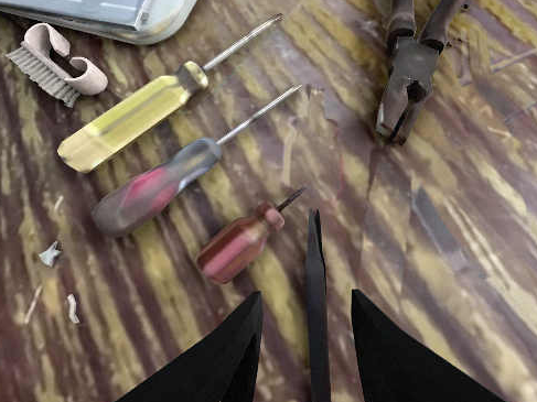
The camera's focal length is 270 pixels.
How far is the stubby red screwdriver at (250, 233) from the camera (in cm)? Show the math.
Real size ≈ 6.9 cm
Opposite edges: (202, 274), (306, 186)
Size in the image = √((306 − 202)² + (274 − 186)²) = 136 px
Distance = focal length × real size / size in the image = 270 × 6.9 / 136 = 13.7 cm
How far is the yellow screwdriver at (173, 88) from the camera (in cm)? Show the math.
Real size ≈ 16.3 cm
Opposite edges: (67, 163), (282, 13)
Size in the image = √((282 − 67)² + (163 − 13)²) = 262 px
Distance = focal length × real size / size in the image = 270 × 16.3 / 262 = 16.8 cm
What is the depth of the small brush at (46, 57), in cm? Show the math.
Real size ≈ 5.6 cm
Opposite edges: (24, 37), (87, 94)
Size in the image = √((87 − 24)² + (94 − 37)²) = 85 px
Distance = focal length × real size / size in the image = 270 × 5.6 / 85 = 17.8 cm
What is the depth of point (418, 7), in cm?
20.0
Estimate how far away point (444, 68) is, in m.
0.184
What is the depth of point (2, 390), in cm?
13.7
